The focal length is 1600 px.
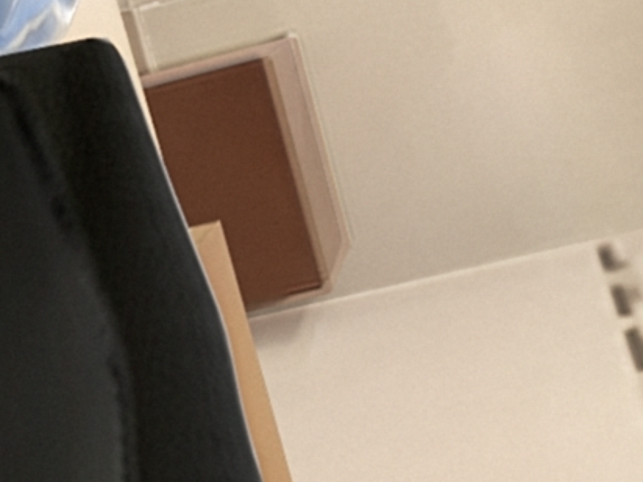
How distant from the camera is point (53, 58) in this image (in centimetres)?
25.9

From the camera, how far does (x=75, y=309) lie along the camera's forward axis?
0.232 metres

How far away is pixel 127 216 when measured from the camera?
0.789 feet

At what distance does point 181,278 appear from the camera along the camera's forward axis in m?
0.236

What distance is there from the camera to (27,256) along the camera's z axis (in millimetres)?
237
